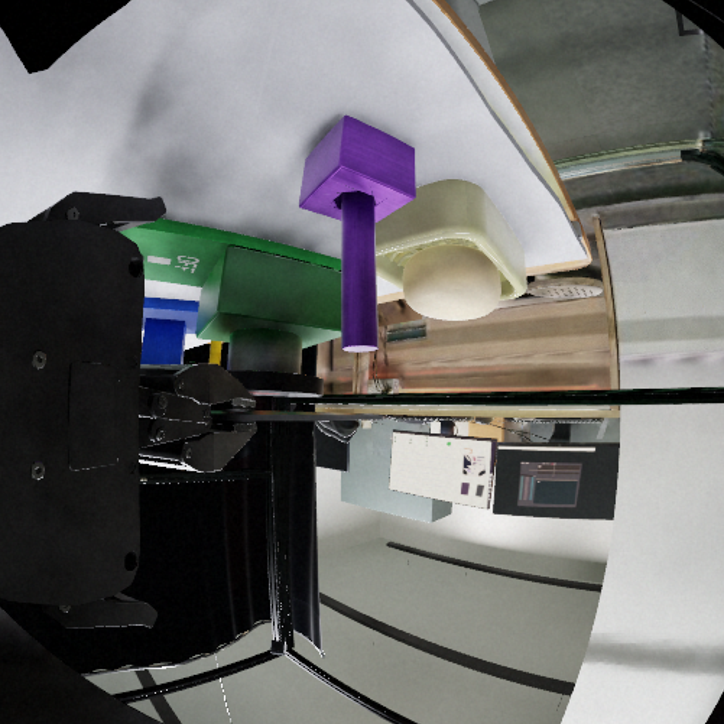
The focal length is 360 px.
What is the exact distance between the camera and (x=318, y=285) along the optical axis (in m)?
0.281

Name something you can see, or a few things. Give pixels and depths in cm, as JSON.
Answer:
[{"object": "purple rod", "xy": [356, 265], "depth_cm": 14.4}, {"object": "purple block", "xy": [346, 145], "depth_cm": 13.0}, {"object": "round cream soap", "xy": [445, 279], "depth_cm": 20.6}]

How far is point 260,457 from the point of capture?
1.940 m

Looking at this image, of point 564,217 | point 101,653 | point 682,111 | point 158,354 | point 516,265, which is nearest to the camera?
point 564,217

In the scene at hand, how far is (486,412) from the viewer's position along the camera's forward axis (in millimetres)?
1288

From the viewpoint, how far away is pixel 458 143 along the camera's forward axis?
14.8cm

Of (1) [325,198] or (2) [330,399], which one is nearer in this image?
(1) [325,198]

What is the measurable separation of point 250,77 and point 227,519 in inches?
75.38

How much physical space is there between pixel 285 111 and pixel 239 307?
0.142 m

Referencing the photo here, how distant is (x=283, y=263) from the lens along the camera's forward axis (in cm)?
26.6

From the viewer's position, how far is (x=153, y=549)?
1281 mm

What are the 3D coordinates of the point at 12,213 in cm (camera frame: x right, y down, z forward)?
(-25.5, -11.3, 16.2)

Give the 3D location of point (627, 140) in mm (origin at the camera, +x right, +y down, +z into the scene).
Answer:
(701, -616, 668)

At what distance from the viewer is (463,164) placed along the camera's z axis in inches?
6.43

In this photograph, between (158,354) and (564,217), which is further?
(158,354)

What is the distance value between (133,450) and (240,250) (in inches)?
8.29

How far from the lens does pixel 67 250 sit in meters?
0.048

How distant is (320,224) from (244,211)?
5.2cm
